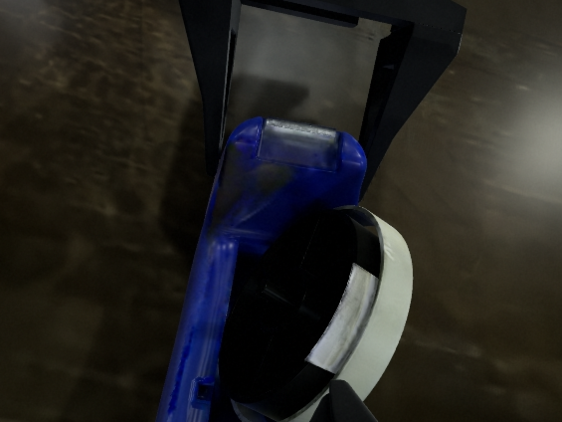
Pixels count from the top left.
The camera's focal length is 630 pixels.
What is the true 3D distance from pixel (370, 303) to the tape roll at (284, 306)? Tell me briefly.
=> Approximately 3.6 cm.
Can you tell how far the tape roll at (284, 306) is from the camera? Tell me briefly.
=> Close to 20.9 cm.
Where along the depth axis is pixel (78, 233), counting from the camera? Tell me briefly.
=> Roughly 31.2 cm from the viewpoint.
